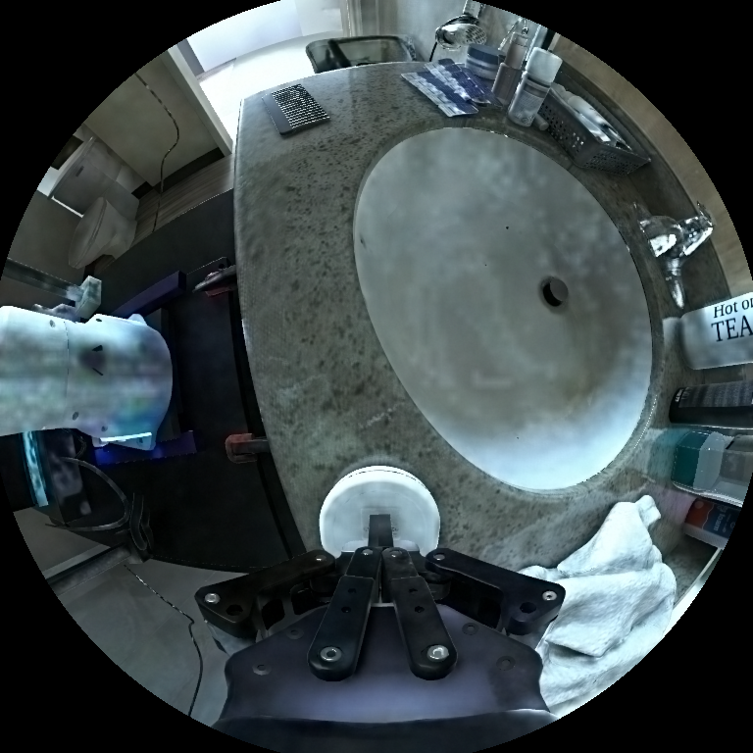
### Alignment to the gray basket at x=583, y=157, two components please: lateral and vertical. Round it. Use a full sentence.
To center the gray basket at x=583, y=157 on the tool axis, the gripper moves 10 inches to the right and 14 inches up.

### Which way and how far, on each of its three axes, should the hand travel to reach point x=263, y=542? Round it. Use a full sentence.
The gripper-frame move from the fingertips to point x=263, y=542 is 6 inches to the left, 5 inches down and 6 inches forward.

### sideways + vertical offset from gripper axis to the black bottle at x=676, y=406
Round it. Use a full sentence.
Pointing the fingers straight at the black bottle at x=676, y=406 calls for a shift of 13 inches to the right and 2 inches up.

